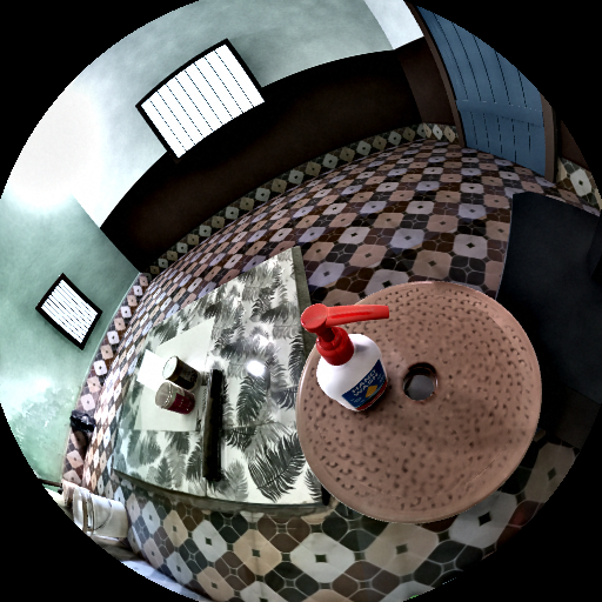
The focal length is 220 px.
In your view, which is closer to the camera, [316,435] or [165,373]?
[316,435]

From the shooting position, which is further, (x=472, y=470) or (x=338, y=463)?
(x=338, y=463)

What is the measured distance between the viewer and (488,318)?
18.4 cm

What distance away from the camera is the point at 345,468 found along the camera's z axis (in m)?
0.164

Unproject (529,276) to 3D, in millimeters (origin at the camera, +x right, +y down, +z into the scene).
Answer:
(436, -46, 251)

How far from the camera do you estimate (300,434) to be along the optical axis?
20.9 centimetres

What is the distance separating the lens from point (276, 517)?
0.376 metres

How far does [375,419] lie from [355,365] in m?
0.089

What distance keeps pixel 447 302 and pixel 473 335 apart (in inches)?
2.15

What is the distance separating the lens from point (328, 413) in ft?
0.695

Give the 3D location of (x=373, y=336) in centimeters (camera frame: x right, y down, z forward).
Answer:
(8.6, 4.3, 24.7)

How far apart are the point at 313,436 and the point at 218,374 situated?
0.642 metres

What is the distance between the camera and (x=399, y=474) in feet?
0.454

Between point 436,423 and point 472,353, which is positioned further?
point 472,353

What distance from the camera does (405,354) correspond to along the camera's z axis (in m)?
0.214

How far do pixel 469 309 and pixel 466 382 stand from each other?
89 millimetres

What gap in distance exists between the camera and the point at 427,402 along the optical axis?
0.558 feet
